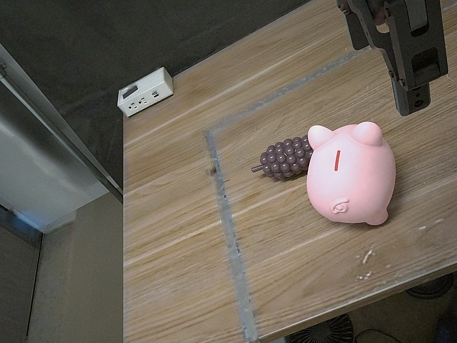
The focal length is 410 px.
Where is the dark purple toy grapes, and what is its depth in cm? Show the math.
Position in the image: (282, 161)
Opposite edges: (276, 143), (288, 176)
Apparent span = √((288 - 276)² + (176 - 143)²) = 35 px
Real span ≈ 6.0 cm
Distance = focal length × real span / apparent span = 410 × 6.0 / 35 = 70.3 cm
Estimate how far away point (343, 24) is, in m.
0.91
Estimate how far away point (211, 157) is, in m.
0.84
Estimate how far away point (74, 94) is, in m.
1.08
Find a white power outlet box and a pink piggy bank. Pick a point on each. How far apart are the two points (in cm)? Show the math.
White power outlet box: pixel (134, 100), depth ≈ 103.4 cm
Pink piggy bank: pixel (340, 183), depth ≈ 53.9 cm
Gap across the image ≈ 42.9 cm
Depth gap = 103.4 - 53.9 = 49.5 cm
Total distance = √(gap across the image² + depth gap²) = √(42.9² + 49.5²) = 65.5 cm
